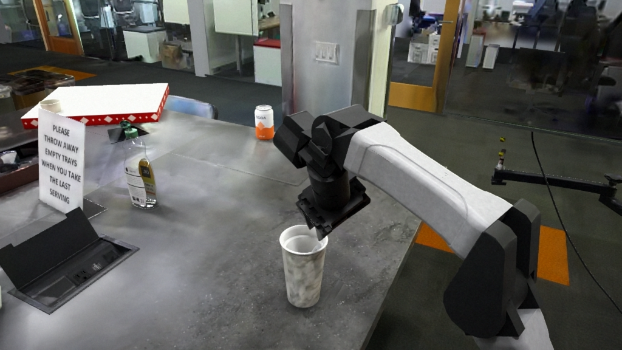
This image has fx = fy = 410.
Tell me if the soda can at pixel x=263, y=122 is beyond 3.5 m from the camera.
Nope
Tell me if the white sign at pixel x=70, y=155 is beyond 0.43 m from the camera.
Yep
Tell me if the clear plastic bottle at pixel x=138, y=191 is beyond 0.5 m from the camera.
Yep
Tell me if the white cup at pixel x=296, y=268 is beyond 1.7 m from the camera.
Nope
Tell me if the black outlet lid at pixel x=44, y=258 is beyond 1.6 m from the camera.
Nope
